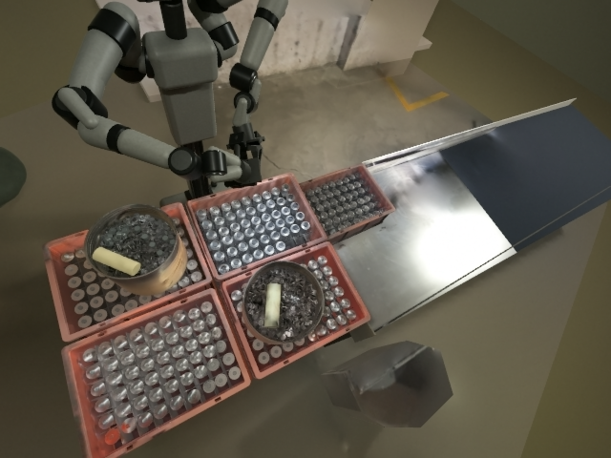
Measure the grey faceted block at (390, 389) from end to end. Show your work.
Real size ~ 61.8 cm
Edges: (334, 406), (446, 373)
Apparent size = sqrt((446 - 334)**2 + (406 - 373)**2) = 117 px
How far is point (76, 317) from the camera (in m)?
0.84
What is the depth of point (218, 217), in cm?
102.0
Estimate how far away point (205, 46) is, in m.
0.88
